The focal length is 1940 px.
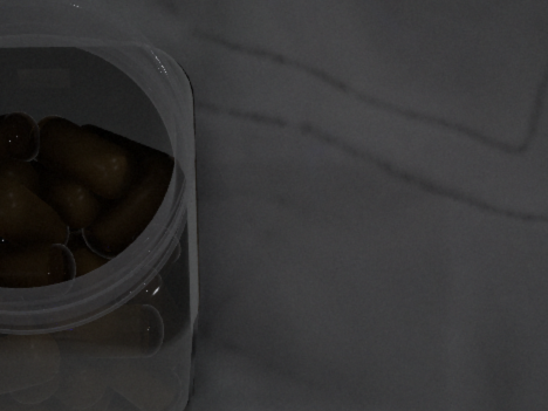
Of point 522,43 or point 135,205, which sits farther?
point 522,43

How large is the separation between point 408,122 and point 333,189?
2.5cm

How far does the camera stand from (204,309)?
0.452 meters

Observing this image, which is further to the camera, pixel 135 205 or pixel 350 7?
pixel 350 7

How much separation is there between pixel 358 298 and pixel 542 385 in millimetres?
47

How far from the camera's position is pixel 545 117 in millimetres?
474

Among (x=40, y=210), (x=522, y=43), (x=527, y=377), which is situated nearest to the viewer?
(x=40, y=210)

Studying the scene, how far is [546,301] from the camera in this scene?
1.488 feet

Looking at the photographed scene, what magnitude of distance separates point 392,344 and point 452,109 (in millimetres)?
63

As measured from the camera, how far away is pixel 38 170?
42.8cm

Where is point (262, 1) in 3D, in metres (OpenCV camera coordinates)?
(-0.003, -0.050, 0.475)

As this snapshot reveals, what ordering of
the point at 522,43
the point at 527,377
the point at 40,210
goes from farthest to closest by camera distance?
the point at 522,43
the point at 527,377
the point at 40,210

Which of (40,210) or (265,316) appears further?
(265,316)

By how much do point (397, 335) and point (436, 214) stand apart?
3.3 cm

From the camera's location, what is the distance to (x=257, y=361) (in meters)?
0.447

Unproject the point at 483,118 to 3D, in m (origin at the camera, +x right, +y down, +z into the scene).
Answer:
(0.051, -0.021, 0.473)

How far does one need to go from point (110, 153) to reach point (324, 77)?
73 millimetres

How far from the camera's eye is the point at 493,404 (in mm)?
445

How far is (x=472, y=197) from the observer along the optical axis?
466 mm

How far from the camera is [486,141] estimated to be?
47.2 centimetres

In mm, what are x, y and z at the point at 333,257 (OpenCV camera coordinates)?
(14, 12, 455)

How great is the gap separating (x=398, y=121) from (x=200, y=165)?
0.161 ft

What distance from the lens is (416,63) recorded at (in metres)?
0.476
